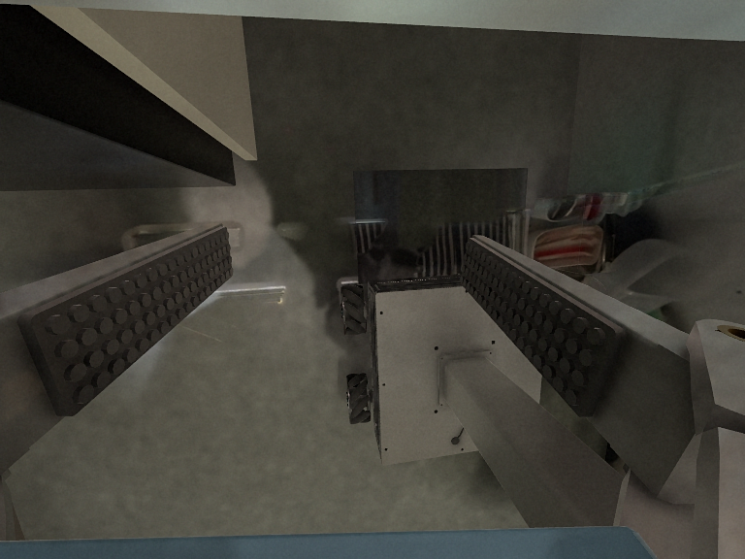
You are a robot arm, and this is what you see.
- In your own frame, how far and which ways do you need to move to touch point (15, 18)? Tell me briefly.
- Approximately 327 millimeters to the left, 169 millimeters up and 245 millimeters forward.
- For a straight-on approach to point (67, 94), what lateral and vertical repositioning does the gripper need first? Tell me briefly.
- Adjust 330 millimeters to the left and 112 millimeters up.
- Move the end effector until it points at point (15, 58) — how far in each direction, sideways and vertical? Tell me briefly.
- You'd go 325 millimeters to the left and 131 millimeters up.
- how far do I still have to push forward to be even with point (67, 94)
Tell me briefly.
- Point (67, 94) is 281 millimeters ahead.
